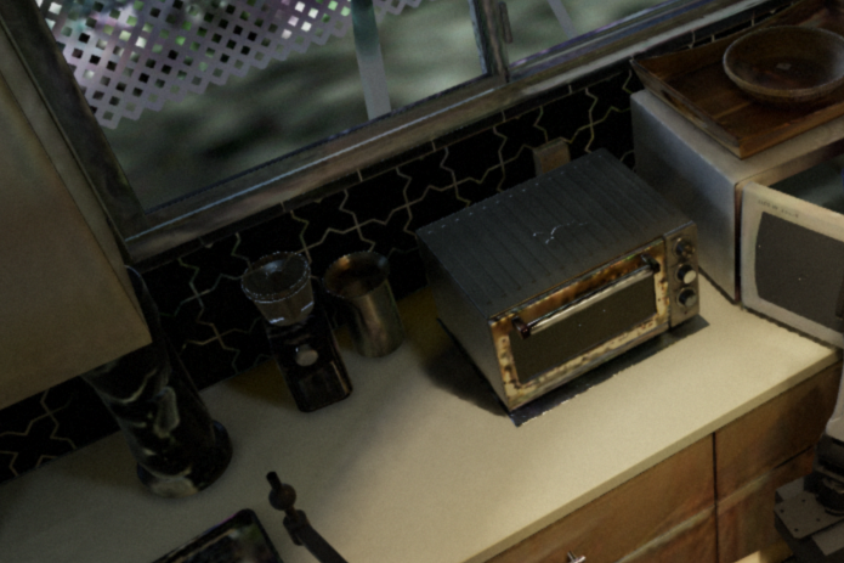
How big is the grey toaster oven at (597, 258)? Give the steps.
Real span ≈ 50.3 cm
Opposite edges: (450, 338), (683, 213)
Span in the image = √((683 − 450)² + (338 − 213)²) = 264 px
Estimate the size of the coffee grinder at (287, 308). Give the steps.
Real span ≈ 30.1 cm
Opposite edges: (267, 255), (325, 405)
Span in the image = √((325 − 267)² + (405 − 255)²) = 161 px
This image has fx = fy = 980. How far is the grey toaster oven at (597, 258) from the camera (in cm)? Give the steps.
Distance from the camera = focal length × real span ÷ span in the image = 980 × 50.3 ÷ 264 = 186.7 cm
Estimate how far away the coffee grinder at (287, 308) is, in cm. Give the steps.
Distance from the camera = focal length × real span ÷ span in the image = 980 × 30.1 ÷ 161 = 183.2 cm
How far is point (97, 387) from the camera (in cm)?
156.9
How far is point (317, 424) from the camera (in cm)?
183.0
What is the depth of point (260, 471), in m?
1.76
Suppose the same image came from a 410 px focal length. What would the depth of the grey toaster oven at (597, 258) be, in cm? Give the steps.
Distance from the camera = focal length × real span ÷ span in the image = 410 × 50.3 ÷ 264 = 78.1 cm
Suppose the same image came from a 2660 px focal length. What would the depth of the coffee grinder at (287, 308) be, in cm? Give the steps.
Distance from the camera = focal length × real span ÷ span in the image = 2660 × 30.1 ÷ 161 = 497.3 cm
